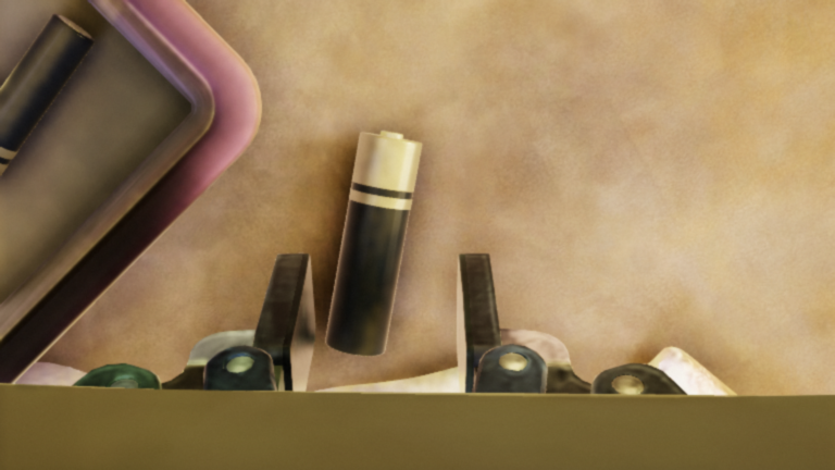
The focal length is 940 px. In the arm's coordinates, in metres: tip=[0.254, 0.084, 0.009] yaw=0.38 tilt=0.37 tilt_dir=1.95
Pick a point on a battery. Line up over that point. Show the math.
Battery: pixel (53, 42)
Spot straight below the gripper: (385, 284)
Gap right in the picture: about -0.070 m
Gap up in the picture: about 0.053 m
Picture right, in the arm's axes = (cos(yaw), sin(yaw)) = (cos(0.38), sin(0.38)) = (0.929, 0.371)
Picture up, in the arm's axes = (-sin(yaw), cos(yaw)) = (-0.371, 0.929)
Move = gap right * picture right + gap up * picture up = -0.070 * (0.929, 0.371) + 0.053 * (-0.371, 0.929) = (-0.085, 0.023) m
Target = tip + move = (0.254, 0.084) + (-0.085, 0.023) = (0.169, 0.107) m
Length of the move = sqrt((-0.085)^2 + 0.023^2) = 0.088 m
Already lined up (within 0.02 m)? 0.088 >= 0.02, so no
